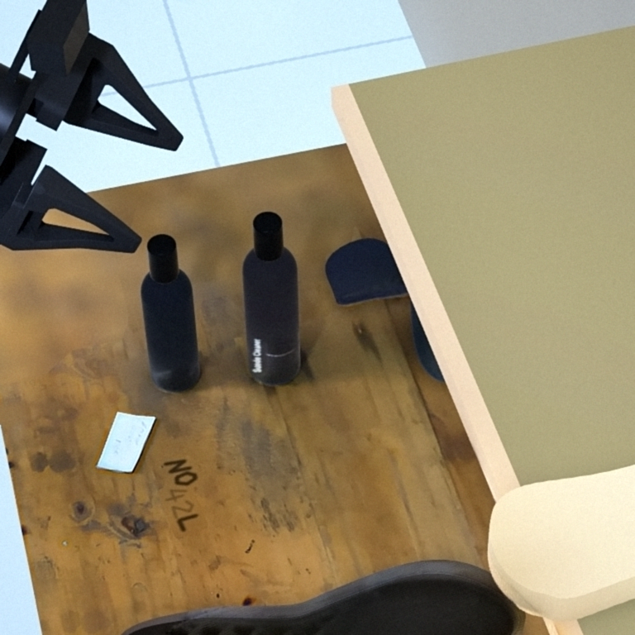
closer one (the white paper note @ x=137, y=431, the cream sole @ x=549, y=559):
The cream sole
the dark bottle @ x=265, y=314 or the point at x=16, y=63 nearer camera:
The point at x=16, y=63
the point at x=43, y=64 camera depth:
1.17 m
